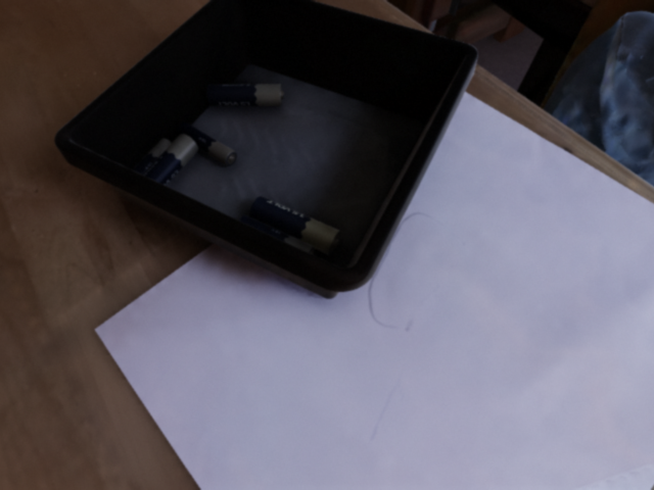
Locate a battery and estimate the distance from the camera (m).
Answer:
(253,99), 0.262 m

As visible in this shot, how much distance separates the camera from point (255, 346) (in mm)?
190

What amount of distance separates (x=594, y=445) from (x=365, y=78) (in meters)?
0.233

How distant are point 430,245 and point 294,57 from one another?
16.3 centimetres

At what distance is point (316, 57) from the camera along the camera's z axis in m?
0.270

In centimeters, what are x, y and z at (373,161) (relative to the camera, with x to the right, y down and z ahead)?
(2.8, -5.2, 24.8)

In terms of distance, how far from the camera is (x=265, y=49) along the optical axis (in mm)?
282

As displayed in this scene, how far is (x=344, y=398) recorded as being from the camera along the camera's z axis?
18.1 cm

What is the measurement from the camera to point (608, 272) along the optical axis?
0.219 m

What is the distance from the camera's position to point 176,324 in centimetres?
19.4

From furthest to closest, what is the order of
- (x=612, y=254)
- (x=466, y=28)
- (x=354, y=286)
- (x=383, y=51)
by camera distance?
1. (x=466, y=28)
2. (x=383, y=51)
3. (x=612, y=254)
4. (x=354, y=286)

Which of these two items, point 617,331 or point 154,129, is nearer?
point 617,331

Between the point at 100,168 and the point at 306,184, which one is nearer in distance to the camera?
the point at 100,168

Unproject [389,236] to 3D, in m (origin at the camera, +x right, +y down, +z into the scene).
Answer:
(0.026, -0.004, 0.167)

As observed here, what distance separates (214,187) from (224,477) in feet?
0.499

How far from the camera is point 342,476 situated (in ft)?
0.543

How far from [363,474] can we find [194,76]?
0.243m

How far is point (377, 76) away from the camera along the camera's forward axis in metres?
0.260
